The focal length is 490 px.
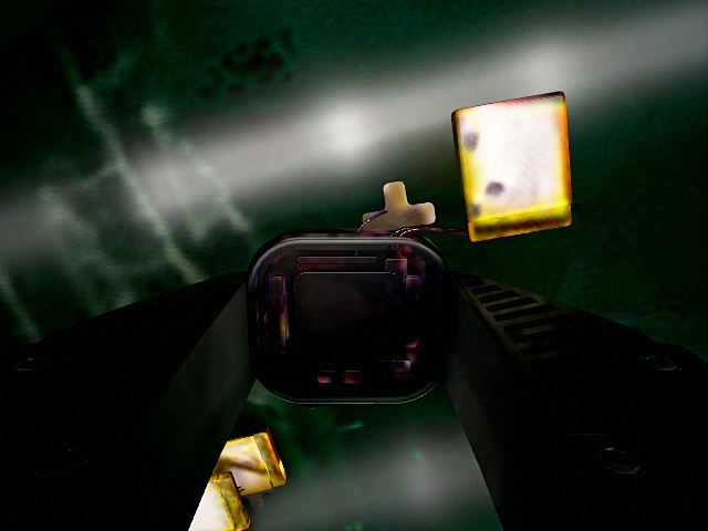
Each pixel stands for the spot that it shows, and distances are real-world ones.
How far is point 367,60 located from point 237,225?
0.07 m

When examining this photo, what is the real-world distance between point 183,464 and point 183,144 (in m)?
0.11

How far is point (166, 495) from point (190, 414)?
12mm

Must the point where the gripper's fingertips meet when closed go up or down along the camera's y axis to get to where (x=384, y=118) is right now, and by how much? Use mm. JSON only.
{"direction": "up", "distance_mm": 60}

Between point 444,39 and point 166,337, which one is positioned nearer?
point 166,337

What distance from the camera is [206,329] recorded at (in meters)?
0.08

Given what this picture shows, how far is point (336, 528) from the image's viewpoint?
0.631 ft

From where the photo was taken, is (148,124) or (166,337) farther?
(148,124)

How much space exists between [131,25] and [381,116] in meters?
0.08

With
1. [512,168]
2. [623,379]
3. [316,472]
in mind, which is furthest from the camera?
[316,472]

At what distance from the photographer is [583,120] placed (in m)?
0.15

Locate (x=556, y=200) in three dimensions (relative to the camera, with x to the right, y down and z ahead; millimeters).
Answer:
(45, -14, 107)

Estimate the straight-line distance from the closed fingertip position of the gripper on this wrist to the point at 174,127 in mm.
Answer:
87

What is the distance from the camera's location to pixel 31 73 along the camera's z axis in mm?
150

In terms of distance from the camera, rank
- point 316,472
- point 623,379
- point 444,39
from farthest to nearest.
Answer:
point 316,472 > point 444,39 > point 623,379

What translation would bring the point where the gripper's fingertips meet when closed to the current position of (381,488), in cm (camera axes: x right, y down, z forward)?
(1.2, 7.2, 6.7)

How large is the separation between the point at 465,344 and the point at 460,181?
37 millimetres

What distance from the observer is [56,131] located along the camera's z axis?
15.5cm

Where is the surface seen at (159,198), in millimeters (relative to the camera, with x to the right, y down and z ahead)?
(-64, -22, 160)

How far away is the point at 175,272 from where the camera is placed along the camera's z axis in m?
0.17

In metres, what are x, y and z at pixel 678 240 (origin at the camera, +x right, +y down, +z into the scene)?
(0.109, -0.008, 0.162)

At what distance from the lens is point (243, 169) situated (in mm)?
157

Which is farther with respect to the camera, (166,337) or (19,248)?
(19,248)

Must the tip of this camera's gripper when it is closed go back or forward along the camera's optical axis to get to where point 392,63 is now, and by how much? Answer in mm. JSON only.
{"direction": "forward", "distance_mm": 29}

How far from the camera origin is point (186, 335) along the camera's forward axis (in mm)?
79

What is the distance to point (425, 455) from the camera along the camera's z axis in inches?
7.24
